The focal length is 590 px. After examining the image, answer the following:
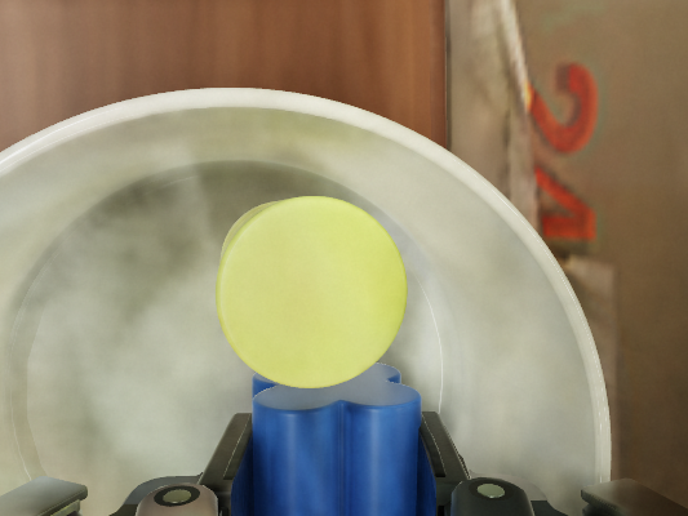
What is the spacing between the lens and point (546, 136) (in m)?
0.16

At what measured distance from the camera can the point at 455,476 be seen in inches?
4.00

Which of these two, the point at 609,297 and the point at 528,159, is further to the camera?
the point at 528,159

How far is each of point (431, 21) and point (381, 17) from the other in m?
0.01

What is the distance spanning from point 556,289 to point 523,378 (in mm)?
32

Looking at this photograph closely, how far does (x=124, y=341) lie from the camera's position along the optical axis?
142 mm

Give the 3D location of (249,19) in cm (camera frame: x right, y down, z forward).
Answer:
(-2.3, -5.8, 14.5)

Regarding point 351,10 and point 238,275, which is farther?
point 351,10

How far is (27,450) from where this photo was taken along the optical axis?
5.50 inches

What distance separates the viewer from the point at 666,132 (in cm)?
12.6

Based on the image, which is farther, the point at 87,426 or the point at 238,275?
the point at 87,426

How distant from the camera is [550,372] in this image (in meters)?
0.11

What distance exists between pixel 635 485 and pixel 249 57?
0.12 m

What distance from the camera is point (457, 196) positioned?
102 millimetres

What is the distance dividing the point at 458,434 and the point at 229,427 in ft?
0.20

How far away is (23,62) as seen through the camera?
13.6 cm

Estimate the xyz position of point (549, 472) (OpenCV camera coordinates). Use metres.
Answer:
(0.040, 0.042, 0.117)

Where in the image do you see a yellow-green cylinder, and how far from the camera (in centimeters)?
[297,258], 9.0 centimeters
